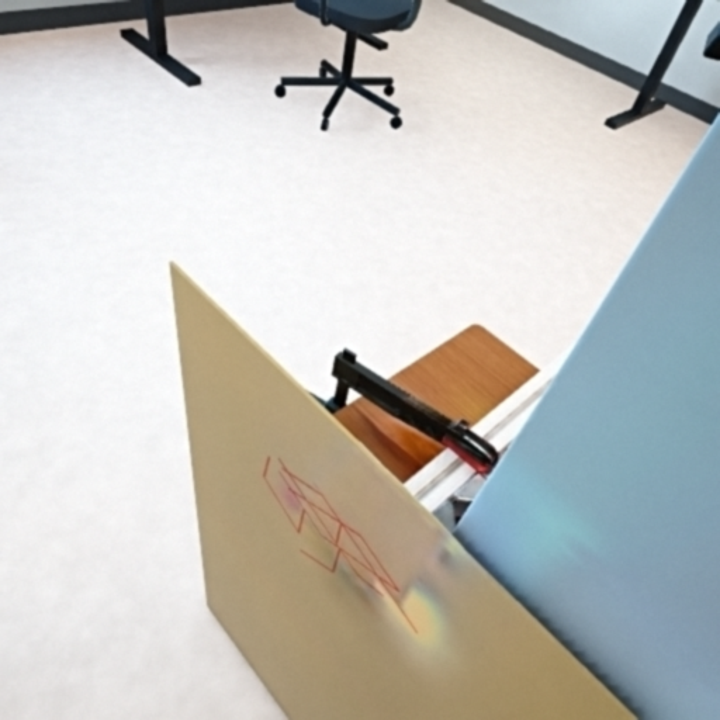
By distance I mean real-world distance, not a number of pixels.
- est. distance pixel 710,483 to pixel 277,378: 31.1cm
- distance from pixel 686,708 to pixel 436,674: 22.7cm
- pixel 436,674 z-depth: 49.1cm
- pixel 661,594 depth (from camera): 29.6cm
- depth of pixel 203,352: 56.4cm
